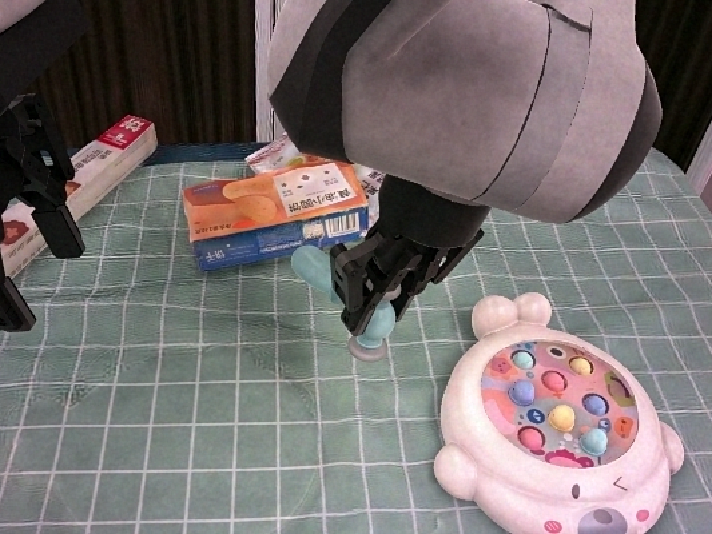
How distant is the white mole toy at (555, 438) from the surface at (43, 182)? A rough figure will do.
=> 18 inches.
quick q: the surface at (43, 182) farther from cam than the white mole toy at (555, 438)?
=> No.
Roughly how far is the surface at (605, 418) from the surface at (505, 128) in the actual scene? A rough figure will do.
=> 17 inches.
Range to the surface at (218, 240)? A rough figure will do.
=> 32 inches.
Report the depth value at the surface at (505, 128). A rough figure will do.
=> 13 inches.
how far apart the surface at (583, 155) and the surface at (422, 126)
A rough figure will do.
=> 3 inches.
